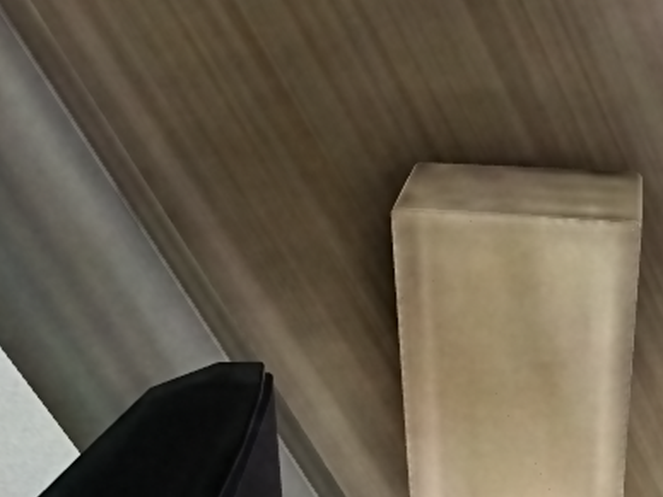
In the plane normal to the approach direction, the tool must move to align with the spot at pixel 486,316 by 0.3 centimetres to the left and 0.9 centimetres up.
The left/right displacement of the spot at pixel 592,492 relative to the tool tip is 1.2 centimetres to the right.
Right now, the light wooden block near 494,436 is 2.0 centimetres from the gripper tips.
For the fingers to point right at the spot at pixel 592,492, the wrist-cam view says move down.
